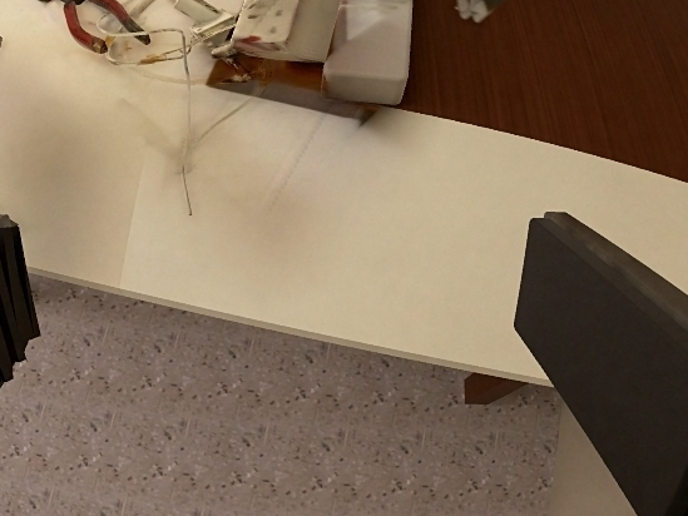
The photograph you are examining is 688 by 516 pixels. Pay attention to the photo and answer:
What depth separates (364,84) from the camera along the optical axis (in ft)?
1.645

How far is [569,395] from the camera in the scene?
71 millimetres

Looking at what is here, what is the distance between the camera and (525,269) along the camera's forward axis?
8.8 centimetres

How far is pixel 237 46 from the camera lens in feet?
1.606

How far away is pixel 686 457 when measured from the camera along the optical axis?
4.6 centimetres

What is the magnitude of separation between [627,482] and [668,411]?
1.1cm

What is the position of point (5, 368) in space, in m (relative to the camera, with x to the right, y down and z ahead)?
(-0.048, 0.016, 0.071)

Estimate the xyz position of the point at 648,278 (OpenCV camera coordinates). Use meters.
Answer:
(0.036, 0.002, 0.063)

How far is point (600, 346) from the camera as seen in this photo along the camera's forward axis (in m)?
0.064

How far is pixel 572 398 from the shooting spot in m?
0.071

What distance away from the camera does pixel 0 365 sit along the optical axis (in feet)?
0.231

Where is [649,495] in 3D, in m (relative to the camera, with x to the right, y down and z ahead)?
(0.032, 0.024, 0.051)

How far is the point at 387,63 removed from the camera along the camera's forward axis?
499 mm

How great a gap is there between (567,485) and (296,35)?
928mm
